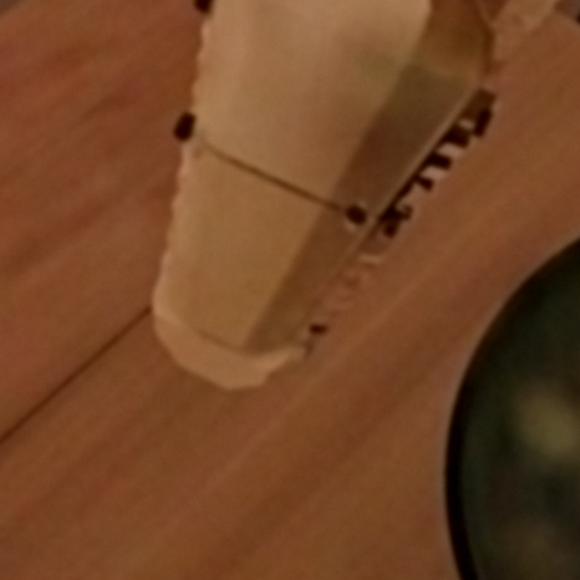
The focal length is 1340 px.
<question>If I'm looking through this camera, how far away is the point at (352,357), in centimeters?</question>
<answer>Roughly 42.9 centimetres from the viewpoint.</answer>
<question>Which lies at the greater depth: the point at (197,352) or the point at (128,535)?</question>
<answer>The point at (128,535) is farther.</answer>
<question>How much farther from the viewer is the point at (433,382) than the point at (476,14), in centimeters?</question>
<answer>Approximately 17.9 centimetres.</answer>
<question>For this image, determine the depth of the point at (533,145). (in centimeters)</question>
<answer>Roughly 47.6 centimetres from the viewpoint.</answer>
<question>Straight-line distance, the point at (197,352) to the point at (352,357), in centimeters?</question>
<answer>Around 16.6 centimetres, point to point.</answer>
